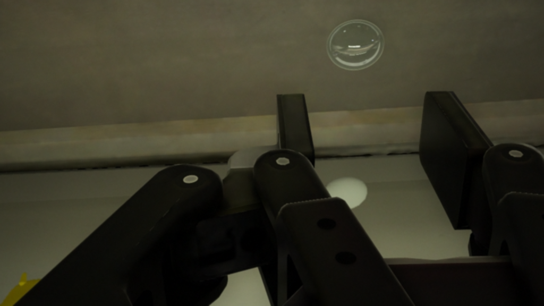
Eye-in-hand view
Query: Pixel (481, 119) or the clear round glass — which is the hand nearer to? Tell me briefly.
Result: Go with the clear round glass.
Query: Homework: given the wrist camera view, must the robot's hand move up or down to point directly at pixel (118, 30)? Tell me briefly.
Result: It's up.
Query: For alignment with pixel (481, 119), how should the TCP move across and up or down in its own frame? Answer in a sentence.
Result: It's 2.1 inches right and 0.8 inches down in the gripper's frame.
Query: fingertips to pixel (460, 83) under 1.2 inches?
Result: nope
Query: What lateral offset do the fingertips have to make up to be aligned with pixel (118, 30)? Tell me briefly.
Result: Should be 2.9 inches left.
